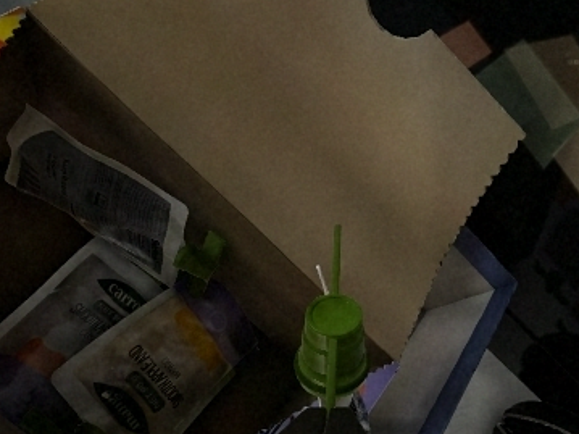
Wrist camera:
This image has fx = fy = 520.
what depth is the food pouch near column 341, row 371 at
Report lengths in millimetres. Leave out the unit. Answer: 116
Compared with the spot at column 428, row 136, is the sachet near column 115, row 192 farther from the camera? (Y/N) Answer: Y
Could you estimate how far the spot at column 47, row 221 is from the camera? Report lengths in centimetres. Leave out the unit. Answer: 36.1
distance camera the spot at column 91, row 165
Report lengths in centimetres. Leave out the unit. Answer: 31.3
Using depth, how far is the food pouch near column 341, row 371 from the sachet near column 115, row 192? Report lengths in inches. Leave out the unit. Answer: 9.0
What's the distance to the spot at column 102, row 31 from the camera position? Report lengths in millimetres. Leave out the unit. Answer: 243
